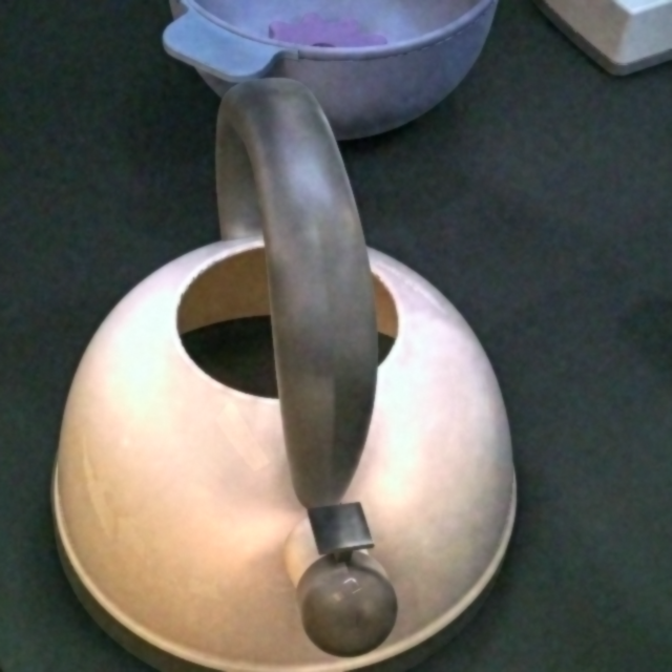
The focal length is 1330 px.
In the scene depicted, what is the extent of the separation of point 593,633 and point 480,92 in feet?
0.786

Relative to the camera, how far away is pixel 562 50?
532 mm

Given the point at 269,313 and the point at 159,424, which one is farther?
the point at 269,313

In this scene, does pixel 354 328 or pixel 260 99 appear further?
pixel 260 99

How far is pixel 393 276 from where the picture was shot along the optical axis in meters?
0.330

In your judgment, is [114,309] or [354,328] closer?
[354,328]

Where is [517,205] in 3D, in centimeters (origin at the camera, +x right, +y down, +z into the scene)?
(6.3, -4.5, 46.2)

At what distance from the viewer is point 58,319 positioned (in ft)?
1.354

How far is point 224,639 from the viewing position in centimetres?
30.8

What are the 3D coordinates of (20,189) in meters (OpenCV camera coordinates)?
(-0.108, -0.050, 0.457)

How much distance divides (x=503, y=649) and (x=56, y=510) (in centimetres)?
12.0

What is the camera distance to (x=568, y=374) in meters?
0.405

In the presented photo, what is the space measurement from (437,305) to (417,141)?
0.544 ft

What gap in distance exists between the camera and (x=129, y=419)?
12.05 inches

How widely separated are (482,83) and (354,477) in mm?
258

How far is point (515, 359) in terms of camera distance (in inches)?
16.08

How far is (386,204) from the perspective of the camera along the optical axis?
459mm

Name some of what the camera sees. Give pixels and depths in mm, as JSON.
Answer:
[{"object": "white kettle", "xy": [329, 398], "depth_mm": 263}]
